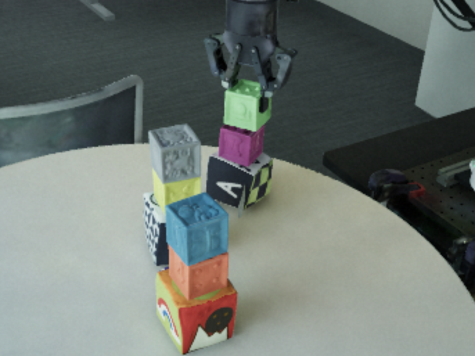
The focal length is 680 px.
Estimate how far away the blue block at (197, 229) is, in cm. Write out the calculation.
Physical size ≈ 7.4 cm
Endpoints: (187, 198), (207, 258)
Size in the image = √((207 - 187)² + (258 - 198)²) = 63 px
Distance = focal length · physical size / size in the image = 680 · 7.4 / 63 = 79.9 cm
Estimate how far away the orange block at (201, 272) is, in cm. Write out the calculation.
Physical size ≈ 7.6 cm
Endpoints: (169, 272), (228, 272)
Size in the image = 228 - 169 = 59 px
Distance = focal length · physical size / size in the image = 680 · 7.6 / 59 = 87.6 cm
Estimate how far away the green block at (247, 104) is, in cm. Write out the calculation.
Physical size ≈ 7.7 cm
Endpoints: (244, 128), (251, 80)
Size in the image = √((251 - 244)² + (128 - 80)²) = 49 px
Distance = focal length · physical size / size in the image = 680 · 7.7 / 49 = 106.9 cm
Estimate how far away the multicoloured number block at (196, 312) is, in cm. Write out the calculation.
Physical size ≈ 10.4 cm
Endpoints: (156, 309), (235, 315)
Size in the image = √((235 - 156)² + (315 - 309)²) = 79 px
Distance = focal length · physical size / size in the image = 680 · 10.4 / 79 = 89.5 cm
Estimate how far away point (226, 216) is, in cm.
77.6
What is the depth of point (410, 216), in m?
1.23
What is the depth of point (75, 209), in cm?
109.6
